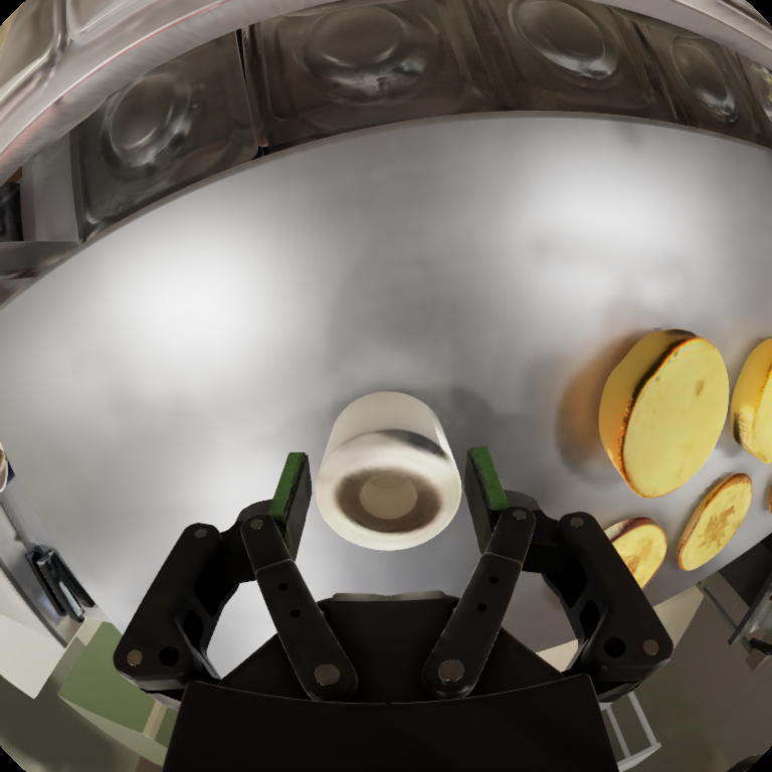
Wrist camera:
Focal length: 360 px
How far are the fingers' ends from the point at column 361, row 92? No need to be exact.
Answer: roughly 23 cm
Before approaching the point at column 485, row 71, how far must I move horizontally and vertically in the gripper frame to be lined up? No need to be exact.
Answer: 7 cm to the right, then 22 cm up
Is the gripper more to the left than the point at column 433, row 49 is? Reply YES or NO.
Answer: YES
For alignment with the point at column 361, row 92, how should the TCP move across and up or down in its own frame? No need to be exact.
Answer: 2 cm to the left, then 20 cm up
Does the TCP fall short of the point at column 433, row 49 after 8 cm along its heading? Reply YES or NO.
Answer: YES
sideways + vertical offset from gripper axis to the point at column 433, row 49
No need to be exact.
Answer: 3 cm to the right, then 24 cm up
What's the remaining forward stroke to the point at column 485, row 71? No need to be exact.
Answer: roughly 13 cm
